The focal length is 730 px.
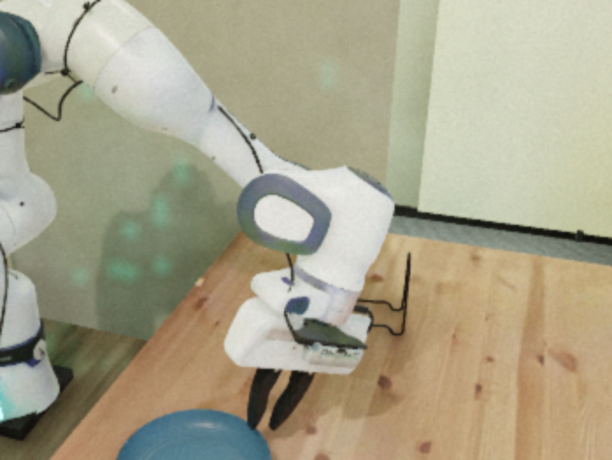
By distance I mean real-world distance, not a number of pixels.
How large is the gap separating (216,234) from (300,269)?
82.9 cm

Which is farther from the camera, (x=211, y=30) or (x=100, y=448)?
(x=211, y=30)

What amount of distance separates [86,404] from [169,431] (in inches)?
14.28

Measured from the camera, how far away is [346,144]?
1513 millimetres

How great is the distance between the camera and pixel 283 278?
34.23 inches

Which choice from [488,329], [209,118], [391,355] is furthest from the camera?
[488,329]

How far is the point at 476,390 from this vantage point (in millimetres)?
1087

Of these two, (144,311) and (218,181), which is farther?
(144,311)

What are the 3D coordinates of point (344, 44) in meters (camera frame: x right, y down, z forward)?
(0.074, -0.359, 1.424)

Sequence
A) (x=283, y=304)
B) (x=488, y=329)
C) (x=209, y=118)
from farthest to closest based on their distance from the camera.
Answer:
(x=488, y=329)
(x=209, y=118)
(x=283, y=304)

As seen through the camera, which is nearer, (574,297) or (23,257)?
(574,297)

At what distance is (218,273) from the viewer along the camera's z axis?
54.05 inches

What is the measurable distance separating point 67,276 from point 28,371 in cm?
67.3

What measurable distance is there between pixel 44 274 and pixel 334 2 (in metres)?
1.018

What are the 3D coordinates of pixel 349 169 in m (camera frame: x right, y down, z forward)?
(0.051, -0.071, 0.860)

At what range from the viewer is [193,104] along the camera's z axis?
35.33 inches

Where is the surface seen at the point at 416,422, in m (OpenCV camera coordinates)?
(0.153, 0.267, 1.021)

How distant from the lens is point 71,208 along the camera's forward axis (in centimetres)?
173.9

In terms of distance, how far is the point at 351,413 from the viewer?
1.032 m

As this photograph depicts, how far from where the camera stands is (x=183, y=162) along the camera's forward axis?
1616 millimetres

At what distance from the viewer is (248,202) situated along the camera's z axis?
85.1 cm

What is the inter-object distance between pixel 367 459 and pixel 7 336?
1.971 ft

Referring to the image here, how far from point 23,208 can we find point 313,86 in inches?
25.17
